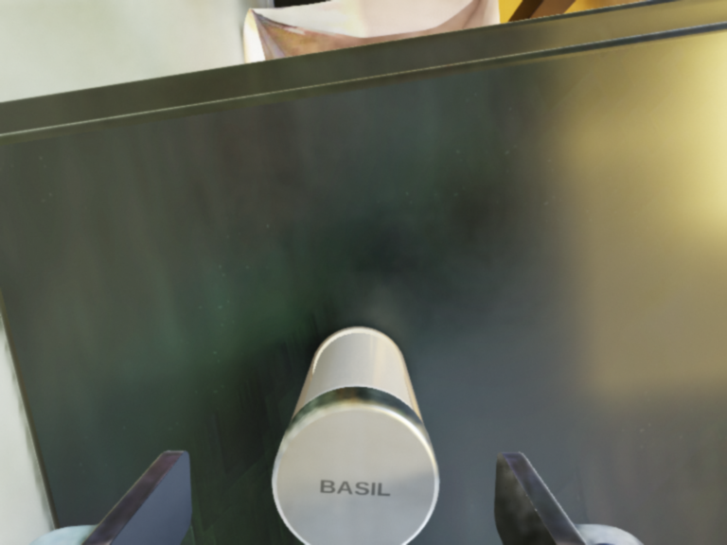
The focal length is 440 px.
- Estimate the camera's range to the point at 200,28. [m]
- 0.581 m
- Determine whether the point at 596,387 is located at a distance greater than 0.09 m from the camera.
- Yes
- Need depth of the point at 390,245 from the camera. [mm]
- 201 mm
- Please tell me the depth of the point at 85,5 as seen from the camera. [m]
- 0.318 m
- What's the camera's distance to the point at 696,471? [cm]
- 21.5 cm
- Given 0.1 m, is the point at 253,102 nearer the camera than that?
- No
